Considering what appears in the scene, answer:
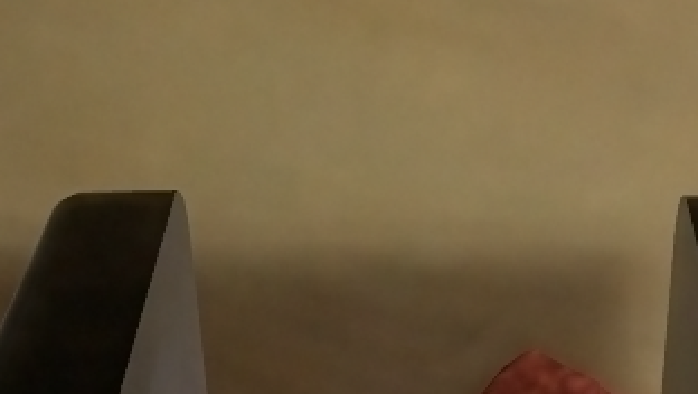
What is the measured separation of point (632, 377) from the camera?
0.25 metres

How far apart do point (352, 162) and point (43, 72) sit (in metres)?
0.05

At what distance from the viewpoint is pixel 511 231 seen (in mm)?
244

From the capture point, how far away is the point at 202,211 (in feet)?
0.81

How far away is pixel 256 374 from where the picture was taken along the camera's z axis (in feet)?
0.84

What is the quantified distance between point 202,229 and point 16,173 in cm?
2.9

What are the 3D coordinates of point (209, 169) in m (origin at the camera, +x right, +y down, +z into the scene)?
(-0.021, -0.004, 0.246)

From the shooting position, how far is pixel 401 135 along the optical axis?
0.24m

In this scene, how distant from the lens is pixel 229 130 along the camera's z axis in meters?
0.24

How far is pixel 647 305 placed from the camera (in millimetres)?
246

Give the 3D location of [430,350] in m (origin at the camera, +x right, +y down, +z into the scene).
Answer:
(0.013, 0.024, 0.251)

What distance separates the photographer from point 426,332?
0.822 feet

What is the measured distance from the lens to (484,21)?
0.23 metres

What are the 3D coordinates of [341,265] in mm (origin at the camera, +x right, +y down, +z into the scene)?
(-1, 10, 248)
